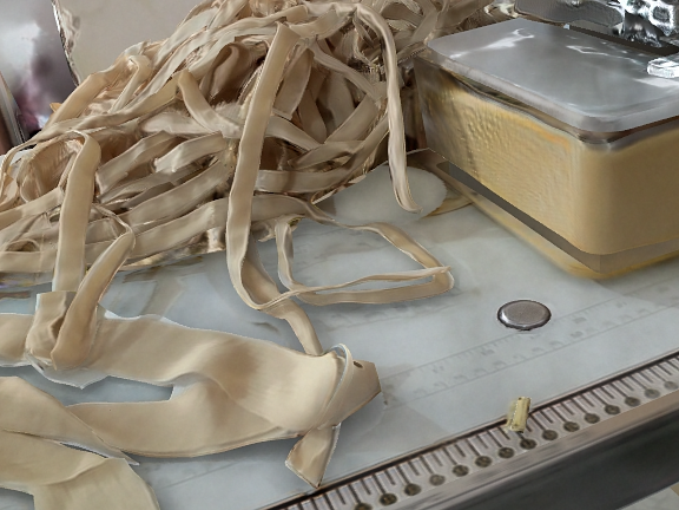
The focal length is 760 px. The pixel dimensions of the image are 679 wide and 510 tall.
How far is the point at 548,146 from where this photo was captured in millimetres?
369

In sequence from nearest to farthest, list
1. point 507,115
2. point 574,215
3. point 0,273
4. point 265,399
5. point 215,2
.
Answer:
1. point 265,399
2. point 574,215
3. point 507,115
4. point 0,273
5. point 215,2

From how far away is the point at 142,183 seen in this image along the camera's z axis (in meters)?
0.472

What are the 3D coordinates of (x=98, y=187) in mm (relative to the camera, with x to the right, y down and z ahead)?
(-152, -43, 484)

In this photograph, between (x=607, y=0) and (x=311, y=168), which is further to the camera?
(x=311, y=168)

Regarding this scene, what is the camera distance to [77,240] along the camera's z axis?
1.429ft

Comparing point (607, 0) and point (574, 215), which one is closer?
point (574, 215)

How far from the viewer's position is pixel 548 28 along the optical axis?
476 millimetres

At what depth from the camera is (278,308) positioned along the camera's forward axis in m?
0.387

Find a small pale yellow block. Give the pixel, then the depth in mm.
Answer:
(520, 425), 292 mm

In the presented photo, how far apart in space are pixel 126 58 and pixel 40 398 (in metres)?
0.293

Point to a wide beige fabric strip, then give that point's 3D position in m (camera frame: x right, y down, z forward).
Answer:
[206,412], at (-0.054, 0.065, 0.313)

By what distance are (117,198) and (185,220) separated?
0.056m

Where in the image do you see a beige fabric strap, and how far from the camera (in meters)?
(320,449), 0.288 meters

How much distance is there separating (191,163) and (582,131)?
23.3 cm

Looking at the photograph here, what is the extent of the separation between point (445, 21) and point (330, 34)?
0.291ft

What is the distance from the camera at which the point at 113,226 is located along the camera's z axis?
0.455 metres

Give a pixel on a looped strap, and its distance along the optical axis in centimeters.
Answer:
[439,288], 38.6 centimeters

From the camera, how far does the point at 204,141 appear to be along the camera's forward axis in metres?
0.460

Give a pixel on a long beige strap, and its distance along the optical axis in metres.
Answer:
(267, 99), 0.450 metres

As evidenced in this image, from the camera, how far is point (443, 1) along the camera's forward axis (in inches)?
21.72

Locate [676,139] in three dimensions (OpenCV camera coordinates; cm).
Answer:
(15.8, -5.4, 34.9)
